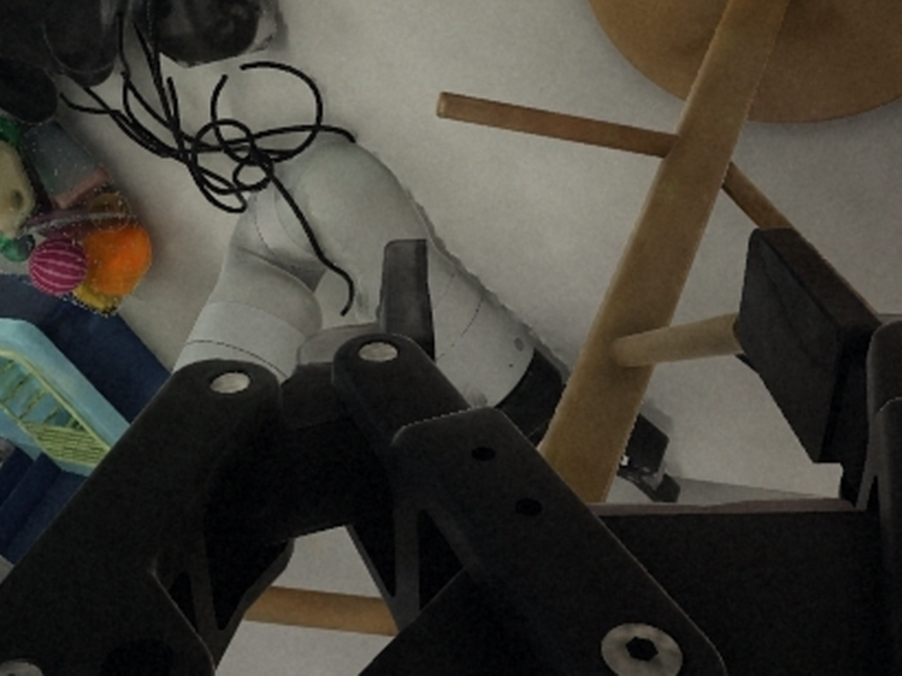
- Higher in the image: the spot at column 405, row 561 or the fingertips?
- The fingertips.
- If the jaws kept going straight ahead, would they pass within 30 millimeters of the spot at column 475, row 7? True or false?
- True.
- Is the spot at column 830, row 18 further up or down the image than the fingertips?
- Up.
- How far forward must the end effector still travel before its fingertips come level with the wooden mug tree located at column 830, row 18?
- ~253 millimeters.
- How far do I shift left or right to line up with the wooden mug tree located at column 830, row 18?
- 140 millimeters to the right.
